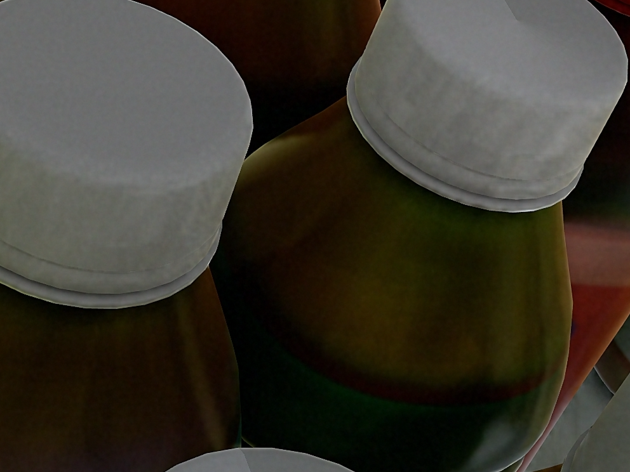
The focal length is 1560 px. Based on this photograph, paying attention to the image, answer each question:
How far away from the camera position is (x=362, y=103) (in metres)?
0.227

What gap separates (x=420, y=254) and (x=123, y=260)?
0.059 metres

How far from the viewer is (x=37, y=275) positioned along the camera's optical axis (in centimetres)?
18.1

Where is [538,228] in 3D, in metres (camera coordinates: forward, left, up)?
(0.233, -0.033, 0.001)

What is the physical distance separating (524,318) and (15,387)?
0.273 ft

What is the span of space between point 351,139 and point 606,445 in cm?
7.2

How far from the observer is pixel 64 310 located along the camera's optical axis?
0.187m

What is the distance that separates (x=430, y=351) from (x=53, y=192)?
0.077 metres

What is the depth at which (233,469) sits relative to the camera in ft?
0.484

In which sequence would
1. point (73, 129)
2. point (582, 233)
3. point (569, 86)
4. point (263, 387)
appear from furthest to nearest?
point (582, 233) → point (263, 387) → point (569, 86) → point (73, 129)

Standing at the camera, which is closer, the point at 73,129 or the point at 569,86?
the point at 73,129

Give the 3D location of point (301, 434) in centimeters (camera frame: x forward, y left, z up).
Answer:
(23.6, 0.2, -3.0)

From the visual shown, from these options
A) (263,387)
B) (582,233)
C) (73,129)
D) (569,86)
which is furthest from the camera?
(582,233)

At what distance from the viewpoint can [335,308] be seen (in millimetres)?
230

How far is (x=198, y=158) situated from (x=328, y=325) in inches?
2.29

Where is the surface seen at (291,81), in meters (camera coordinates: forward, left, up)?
(0.274, 0.004, 0.027)

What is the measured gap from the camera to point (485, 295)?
0.231 meters

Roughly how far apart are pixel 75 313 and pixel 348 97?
0.063 meters

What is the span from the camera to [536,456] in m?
0.480

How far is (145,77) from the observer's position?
18.7cm

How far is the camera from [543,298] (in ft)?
0.786
